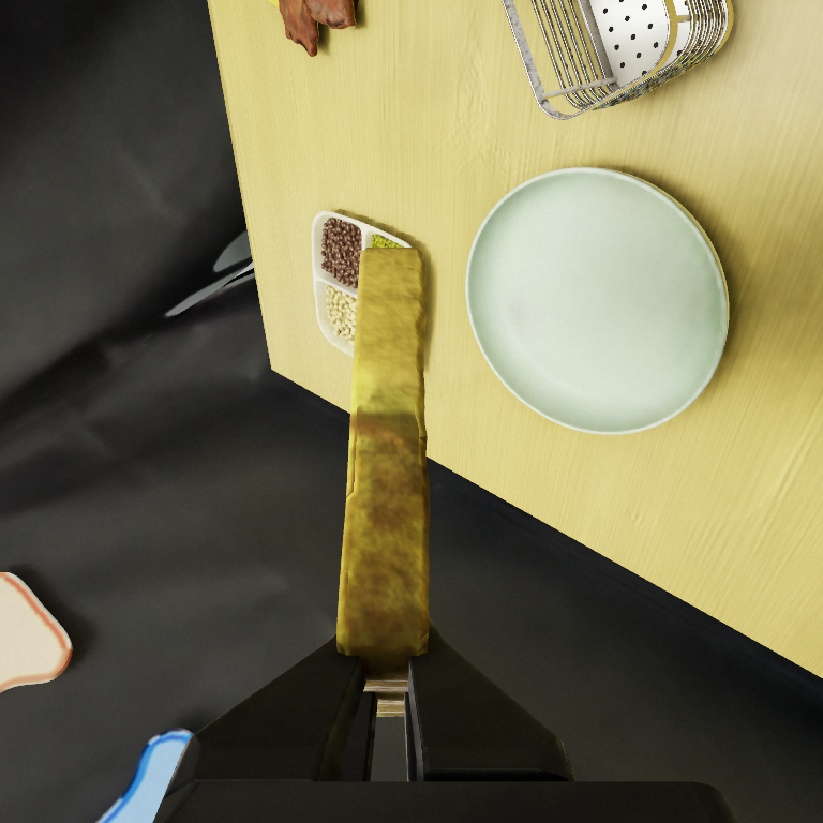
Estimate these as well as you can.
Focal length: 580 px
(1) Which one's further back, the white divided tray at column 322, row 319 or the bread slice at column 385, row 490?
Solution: The white divided tray
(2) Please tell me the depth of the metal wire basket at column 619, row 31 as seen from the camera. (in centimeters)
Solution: Around 35 cm
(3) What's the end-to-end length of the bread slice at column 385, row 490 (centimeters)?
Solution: Around 13 cm
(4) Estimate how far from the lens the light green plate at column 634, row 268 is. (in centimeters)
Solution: Around 42 cm
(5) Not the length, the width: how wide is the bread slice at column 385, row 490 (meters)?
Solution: Around 0.02 m
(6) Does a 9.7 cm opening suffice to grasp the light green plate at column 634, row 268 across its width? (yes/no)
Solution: No
